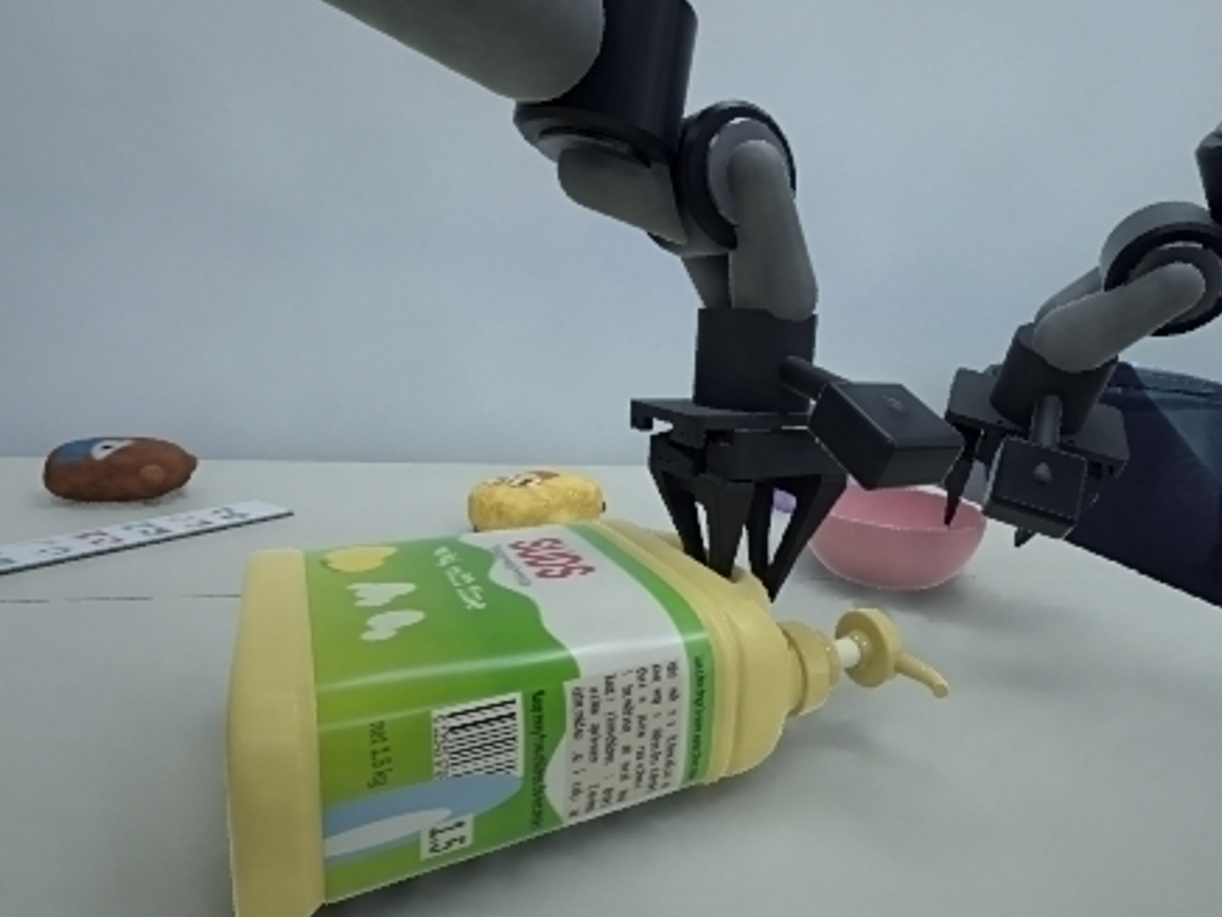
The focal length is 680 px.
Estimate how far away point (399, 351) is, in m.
0.754
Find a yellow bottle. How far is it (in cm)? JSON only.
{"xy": [441, 649], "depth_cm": 19.9}
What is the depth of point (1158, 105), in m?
0.906
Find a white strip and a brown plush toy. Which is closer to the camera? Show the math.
White strip: at (54, 545), depth ≈ 44.4 cm
Brown plush toy: at (68, 466), depth ≈ 53.1 cm
Comparison: 44.4 < 53.1
Closer: white strip
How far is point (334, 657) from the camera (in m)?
0.188
